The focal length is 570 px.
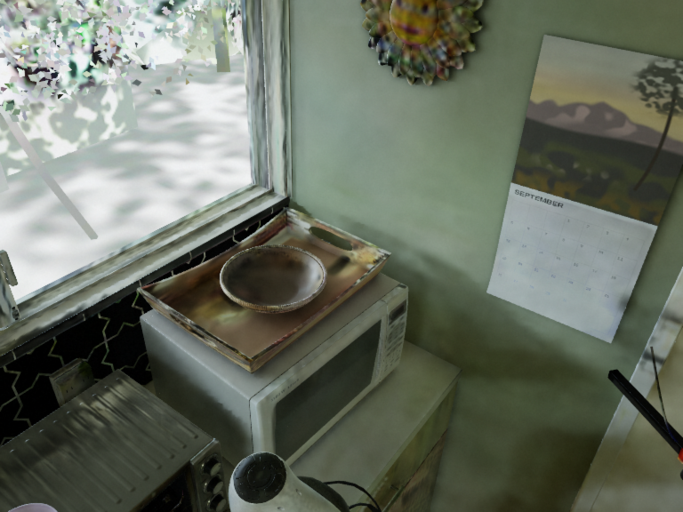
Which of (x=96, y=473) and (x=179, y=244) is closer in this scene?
(x=96, y=473)

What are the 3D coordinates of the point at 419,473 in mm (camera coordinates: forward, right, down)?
(1669, 229, 641)

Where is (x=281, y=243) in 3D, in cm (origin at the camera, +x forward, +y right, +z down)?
(156.0, -16.5, -3.6)

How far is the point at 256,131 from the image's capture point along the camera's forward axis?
1688 millimetres

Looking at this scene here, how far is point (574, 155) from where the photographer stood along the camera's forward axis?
3.751 ft

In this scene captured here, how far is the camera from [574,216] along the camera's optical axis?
1197mm

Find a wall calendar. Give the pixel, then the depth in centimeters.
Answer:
[547, 260], 128.4 centimeters

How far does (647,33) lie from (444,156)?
485 millimetres

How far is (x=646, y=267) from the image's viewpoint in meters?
1.17

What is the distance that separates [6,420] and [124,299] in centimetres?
34.8

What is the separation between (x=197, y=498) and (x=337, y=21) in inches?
43.24

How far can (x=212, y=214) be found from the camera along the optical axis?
1633mm

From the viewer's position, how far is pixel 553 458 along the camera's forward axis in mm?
1559

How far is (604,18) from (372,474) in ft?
3.50

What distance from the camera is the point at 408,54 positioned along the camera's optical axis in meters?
1.25

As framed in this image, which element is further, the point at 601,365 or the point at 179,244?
the point at 179,244

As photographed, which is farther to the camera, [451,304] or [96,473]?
[451,304]

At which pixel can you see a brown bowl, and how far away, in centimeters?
(251, 276), 139.8 centimeters

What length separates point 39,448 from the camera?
106.0cm
